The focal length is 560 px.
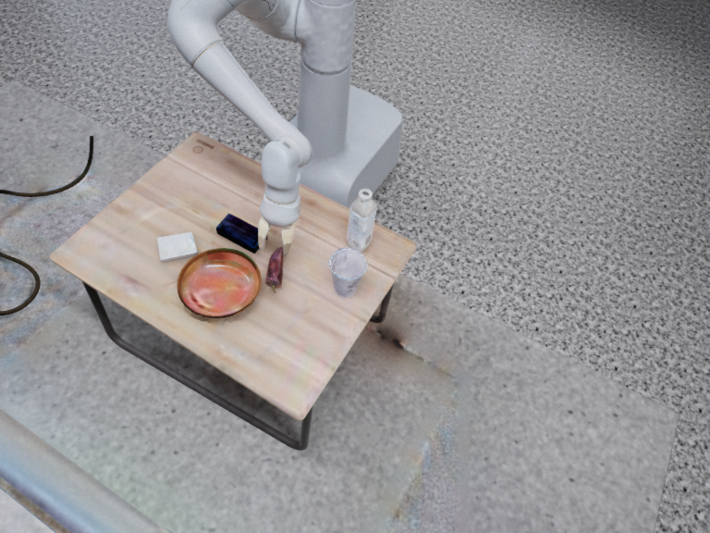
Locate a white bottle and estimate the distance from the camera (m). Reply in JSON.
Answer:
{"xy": [364, 219], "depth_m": 1.434}

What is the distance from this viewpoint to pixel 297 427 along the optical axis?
5.669 ft

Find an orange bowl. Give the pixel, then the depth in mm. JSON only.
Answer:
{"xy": [229, 278], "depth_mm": 1467}

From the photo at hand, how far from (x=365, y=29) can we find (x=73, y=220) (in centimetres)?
175.9

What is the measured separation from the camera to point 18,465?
1205 millimetres

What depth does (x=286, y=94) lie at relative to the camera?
2.59 metres

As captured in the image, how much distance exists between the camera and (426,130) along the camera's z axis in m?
2.54

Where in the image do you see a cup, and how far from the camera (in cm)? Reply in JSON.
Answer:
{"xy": [348, 262], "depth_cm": 145.0}

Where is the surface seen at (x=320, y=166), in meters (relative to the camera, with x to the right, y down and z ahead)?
(-0.121, -0.350, 1.947)

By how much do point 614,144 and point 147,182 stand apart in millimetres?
2066

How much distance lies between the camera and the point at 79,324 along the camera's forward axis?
1.86 metres

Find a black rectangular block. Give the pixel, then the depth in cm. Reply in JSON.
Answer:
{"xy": [238, 230], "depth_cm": 153.5}

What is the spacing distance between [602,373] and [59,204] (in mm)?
2079

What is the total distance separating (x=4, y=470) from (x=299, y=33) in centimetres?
129.6

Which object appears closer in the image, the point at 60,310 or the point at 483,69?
the point at 60,310

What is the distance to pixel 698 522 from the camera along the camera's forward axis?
5.473ft

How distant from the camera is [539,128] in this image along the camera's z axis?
2.61m

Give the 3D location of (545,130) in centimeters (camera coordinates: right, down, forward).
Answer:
(88.9, -63.0, 260.1)

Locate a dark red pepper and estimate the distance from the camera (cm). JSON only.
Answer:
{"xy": [275, 266], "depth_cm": 146.6}

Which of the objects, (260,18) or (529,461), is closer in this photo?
(260,18)

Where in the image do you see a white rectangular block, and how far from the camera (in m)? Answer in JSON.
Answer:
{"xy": [180, 248], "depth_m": 1.497}

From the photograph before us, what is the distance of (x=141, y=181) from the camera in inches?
64.52
